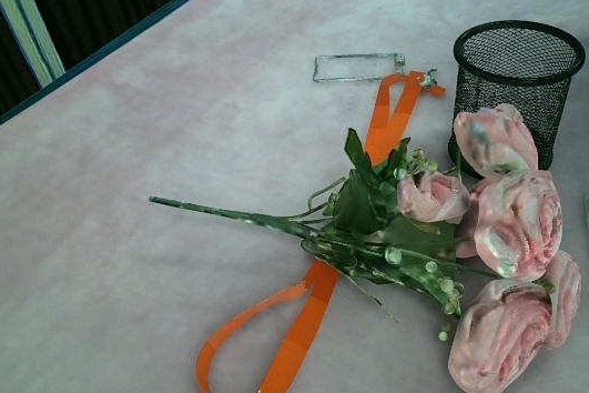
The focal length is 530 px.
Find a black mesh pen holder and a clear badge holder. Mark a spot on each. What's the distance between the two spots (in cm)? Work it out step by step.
Black mesh pen holder: pixel (464, 37), depth ≈ 40.2 cm
Clear badge holder: pixel (368, 62), depth ≈ 57.1 cm
Gap across the image ≈ 6.2 cm
Depth gap = 57.1 - 40.2 = 16.9 cm
Straight-line distance = √(gap across the image² + depth gap²) = √(6.2² + 16.9²) = 18.0 cm
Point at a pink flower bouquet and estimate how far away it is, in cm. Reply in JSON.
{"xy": [508, 201], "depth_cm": 27.3}
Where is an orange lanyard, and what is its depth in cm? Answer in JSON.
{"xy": [276, 371], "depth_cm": 31.0}
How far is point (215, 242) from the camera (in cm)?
39.9
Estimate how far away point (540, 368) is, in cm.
30.7
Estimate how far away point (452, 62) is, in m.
0.560
